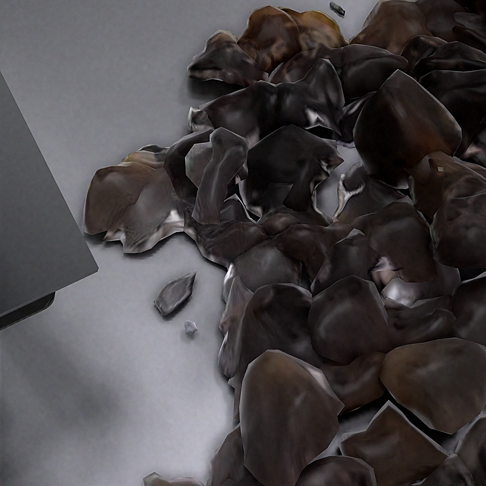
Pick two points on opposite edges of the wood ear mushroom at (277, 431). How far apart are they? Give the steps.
Physical size ≈ 3.8 cm
Opposite edges: (257, 479), (308, 363)
Size in pixels = √((308 − 257)² + (479 − 363)²) = 127 px
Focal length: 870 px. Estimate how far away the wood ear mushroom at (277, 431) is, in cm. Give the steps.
Distance from the camera = focal length × physical size / size in pixels = 870 × 3.8 / 127 = 26.0 cm
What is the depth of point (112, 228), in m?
0.324
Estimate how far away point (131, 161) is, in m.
0.336
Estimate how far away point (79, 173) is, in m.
0.350
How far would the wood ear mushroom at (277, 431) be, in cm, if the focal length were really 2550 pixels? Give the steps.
Distance from the camera = focal length × physical size / size in pixels = 2550 × 3.8 / 127 = 76.3 cm
